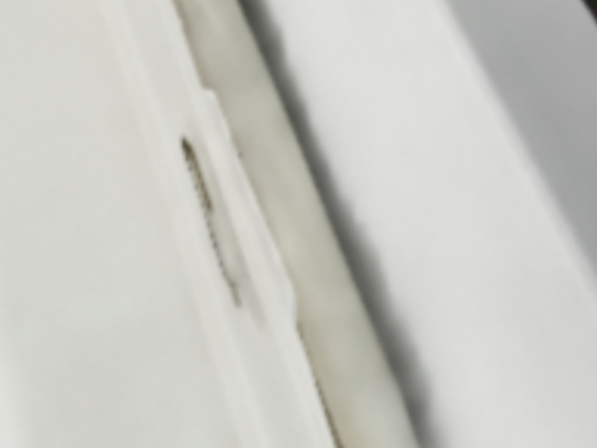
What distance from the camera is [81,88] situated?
19.7cm

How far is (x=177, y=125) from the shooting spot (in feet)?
0.622

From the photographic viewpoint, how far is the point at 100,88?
0.198 m

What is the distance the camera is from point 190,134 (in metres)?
0.188

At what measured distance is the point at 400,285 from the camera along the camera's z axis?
0.209 m

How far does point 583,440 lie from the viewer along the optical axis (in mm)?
172

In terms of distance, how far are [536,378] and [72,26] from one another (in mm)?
114

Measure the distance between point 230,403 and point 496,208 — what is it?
0.194ft

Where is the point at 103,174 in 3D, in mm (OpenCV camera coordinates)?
(-38, -10, 189)

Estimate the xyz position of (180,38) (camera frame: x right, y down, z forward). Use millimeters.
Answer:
(-24, -38, 196)

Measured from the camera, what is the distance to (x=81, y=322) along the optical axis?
0.176 meters

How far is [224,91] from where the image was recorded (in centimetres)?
22.6
